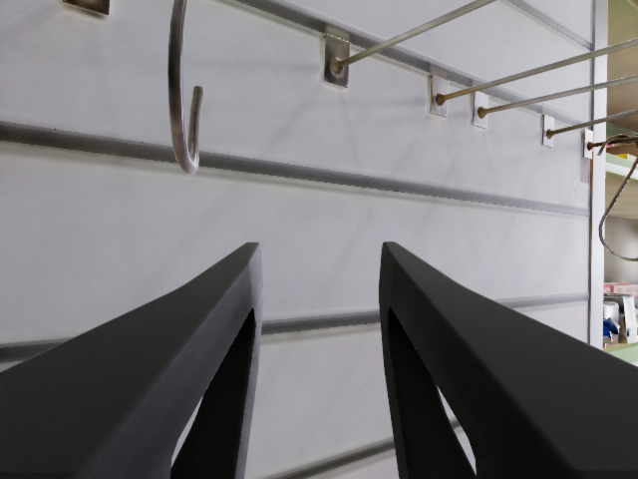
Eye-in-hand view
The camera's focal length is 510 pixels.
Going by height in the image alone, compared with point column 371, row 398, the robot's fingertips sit higher.
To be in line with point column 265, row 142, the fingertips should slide 0.035 m to the left.
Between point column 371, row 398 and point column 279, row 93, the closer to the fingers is point column 279, row 93.
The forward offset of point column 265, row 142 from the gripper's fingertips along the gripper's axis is 0.220 m.
